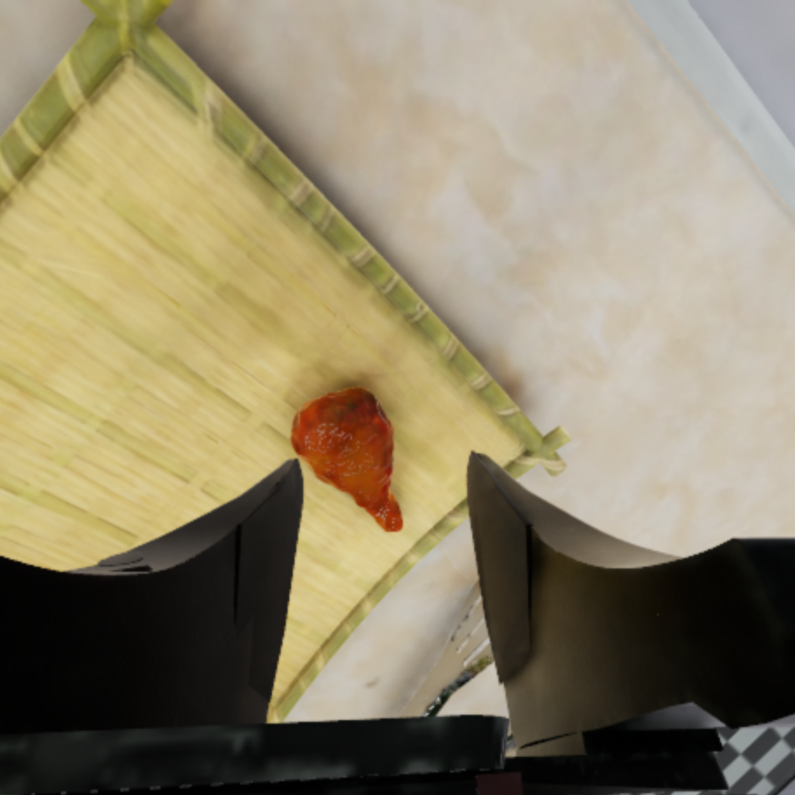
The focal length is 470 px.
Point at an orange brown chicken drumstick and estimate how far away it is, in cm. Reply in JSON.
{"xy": [326, 436], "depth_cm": 17.7}
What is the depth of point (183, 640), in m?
0.071
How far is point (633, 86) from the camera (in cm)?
20.0
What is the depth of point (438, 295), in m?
0.204
